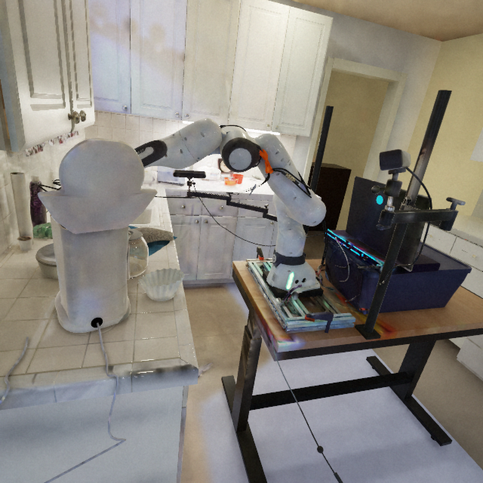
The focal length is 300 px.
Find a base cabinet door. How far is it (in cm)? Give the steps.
Position in the image: (214, 235)
Opposite edges: (199, 246), (233, 249)
Size in pixels = √((233 - 199)² + (249 - 246)²) = 34 px
Real size ≈ 30.1 cm
Distance from the camera = focal length · real size / size in pixels = 300 · 30.1 / 34 = 265.6 cm
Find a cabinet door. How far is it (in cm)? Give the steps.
Position in the image: (250, 115)
Opposite edges: (234, 61), (280, 67)
Size in pixels = √((280 - 234)² + (67 - 61)²) = 46 px
Real size ≈ 38.4 cm
Distance from the camera = focal length · real size / size in pixels = 300 · 38.4 / 46 = 250.4 cm
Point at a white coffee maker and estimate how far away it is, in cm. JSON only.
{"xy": [98, 180], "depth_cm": 57.9}
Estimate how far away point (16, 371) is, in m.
0.666
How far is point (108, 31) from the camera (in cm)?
207.6
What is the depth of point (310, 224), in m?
1.057
